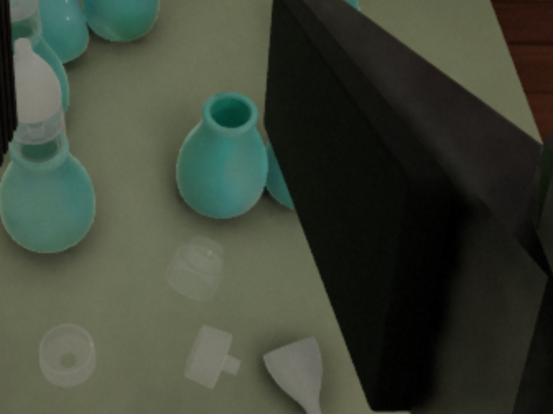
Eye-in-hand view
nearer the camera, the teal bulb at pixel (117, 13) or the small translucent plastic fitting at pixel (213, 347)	The small translucent plastic fitting
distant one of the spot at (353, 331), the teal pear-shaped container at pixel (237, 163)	The teal pear-shaped container at pixel (237, 163)
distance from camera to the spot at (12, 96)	11 centimetres
